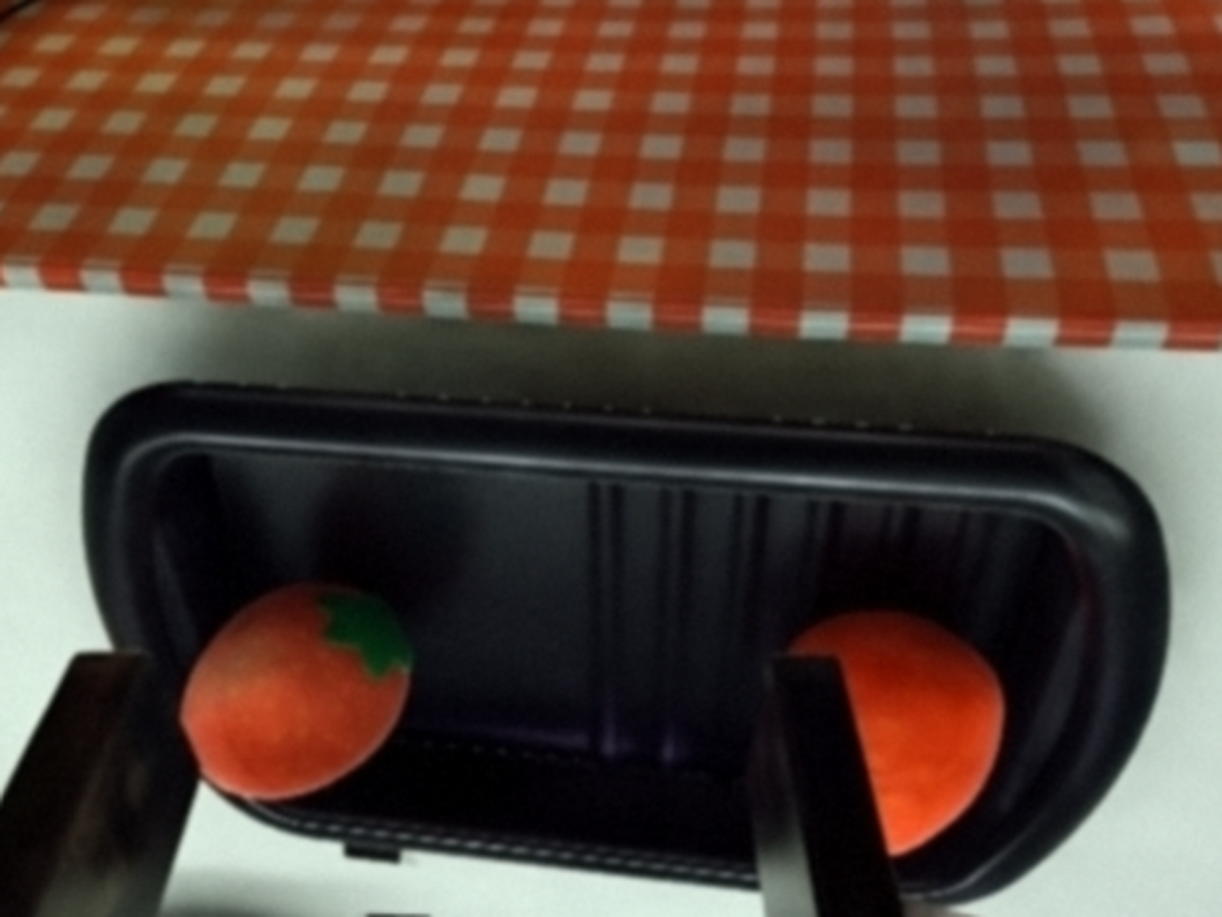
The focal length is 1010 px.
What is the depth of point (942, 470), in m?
0.197
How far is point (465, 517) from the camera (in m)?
0.259
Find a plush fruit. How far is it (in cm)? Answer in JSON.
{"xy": [241, 710], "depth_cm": 22.2}
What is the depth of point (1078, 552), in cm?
20.6
